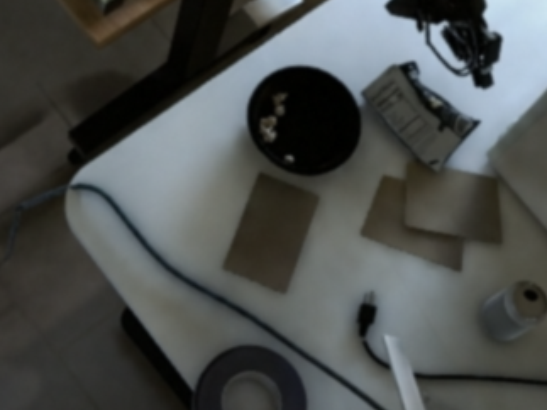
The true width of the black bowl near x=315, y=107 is 0.2 m.
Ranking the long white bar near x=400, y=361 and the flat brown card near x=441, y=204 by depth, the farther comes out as the flat brown card.
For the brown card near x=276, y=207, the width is 0.1 m.
